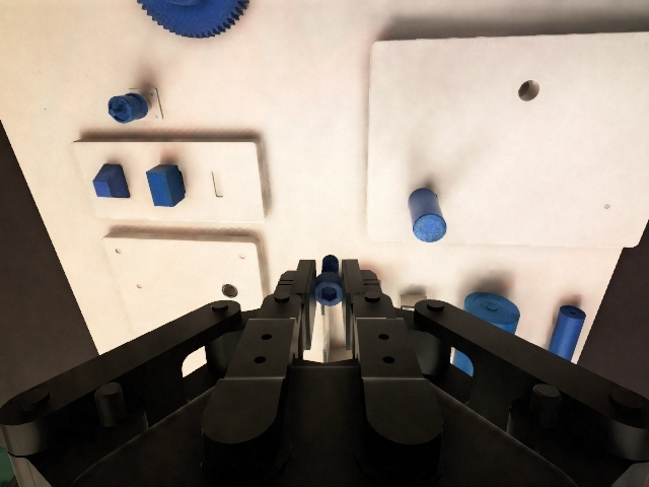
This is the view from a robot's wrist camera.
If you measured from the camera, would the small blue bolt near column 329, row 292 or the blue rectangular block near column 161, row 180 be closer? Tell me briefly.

The closer one is the small blue bolt.

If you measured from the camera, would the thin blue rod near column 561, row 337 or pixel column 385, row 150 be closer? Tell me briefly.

The closer one is pixel column 385, row 150.

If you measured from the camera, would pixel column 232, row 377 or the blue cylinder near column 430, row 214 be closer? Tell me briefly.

The closer one is pixel column 232, row 377.

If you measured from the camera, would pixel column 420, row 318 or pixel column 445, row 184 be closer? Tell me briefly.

The closer one is pixel column 420, row 318.

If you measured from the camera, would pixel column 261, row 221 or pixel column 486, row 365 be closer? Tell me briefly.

The closer one is pixel column 486, row 365.

